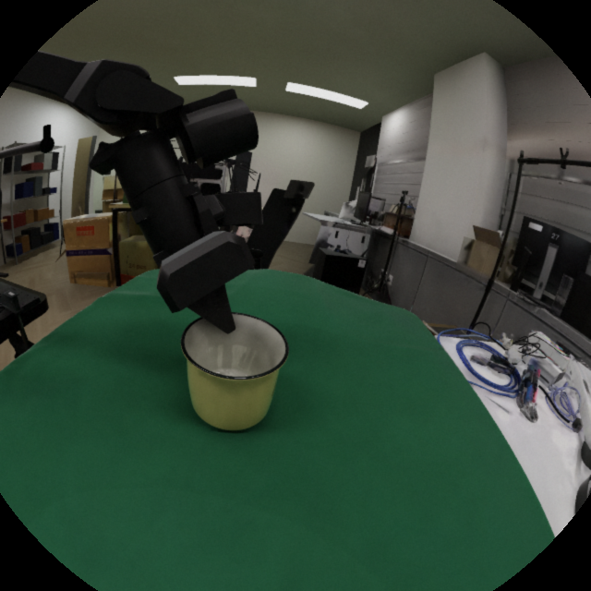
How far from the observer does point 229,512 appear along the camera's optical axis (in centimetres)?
13.3

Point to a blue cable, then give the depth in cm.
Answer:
(504, 387), 33.6 cm

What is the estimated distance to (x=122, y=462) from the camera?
0.463 feet

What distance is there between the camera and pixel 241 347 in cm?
26.2

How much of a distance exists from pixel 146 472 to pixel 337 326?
0.360 metres

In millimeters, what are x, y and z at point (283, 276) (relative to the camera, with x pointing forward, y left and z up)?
(612, 29, 47)

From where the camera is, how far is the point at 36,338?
39.75 inches

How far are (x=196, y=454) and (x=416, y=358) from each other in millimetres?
361

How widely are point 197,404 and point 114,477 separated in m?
0.110

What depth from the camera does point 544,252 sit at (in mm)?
954

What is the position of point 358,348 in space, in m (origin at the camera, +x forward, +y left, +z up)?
(0.380, -0.102, -0.086)

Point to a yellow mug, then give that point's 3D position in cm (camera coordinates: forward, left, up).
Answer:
(242,363), at (27.0, 6.1, -7.8)

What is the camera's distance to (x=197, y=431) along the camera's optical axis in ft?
0.653

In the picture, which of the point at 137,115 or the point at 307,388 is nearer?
the point at 137,115

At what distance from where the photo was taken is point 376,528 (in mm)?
127

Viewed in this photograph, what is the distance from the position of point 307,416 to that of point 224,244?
0.663 ft

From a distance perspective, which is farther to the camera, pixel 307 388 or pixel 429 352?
pixel 429 352

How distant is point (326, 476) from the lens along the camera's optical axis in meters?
0.176

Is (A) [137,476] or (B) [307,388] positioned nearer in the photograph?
(A) [137,476]
